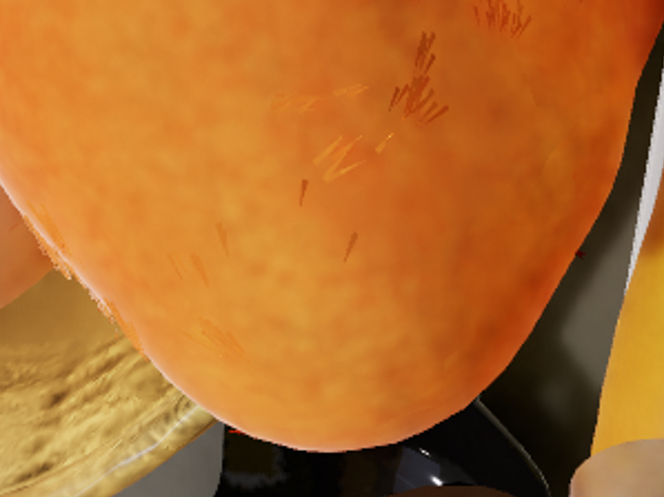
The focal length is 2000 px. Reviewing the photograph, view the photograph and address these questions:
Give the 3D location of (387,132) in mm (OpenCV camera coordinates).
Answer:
(5, -10, 176)

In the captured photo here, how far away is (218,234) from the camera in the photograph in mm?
178

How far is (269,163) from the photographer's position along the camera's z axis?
0.176 meters

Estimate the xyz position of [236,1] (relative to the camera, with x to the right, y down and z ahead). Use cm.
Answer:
(-0.8, -2.1, 17.4)

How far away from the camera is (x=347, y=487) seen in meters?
0.338

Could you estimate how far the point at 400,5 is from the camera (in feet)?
0.579

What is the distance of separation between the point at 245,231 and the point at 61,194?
0.065 feet

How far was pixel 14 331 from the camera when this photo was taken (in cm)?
30.5

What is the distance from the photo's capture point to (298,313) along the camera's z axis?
178 millimetres

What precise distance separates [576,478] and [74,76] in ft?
0.216

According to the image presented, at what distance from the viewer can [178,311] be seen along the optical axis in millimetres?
184

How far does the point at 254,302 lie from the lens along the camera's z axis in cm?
17.9

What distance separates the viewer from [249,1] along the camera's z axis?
0.570ft

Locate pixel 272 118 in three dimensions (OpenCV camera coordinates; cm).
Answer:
(-0.5, -1.1, 17.5)
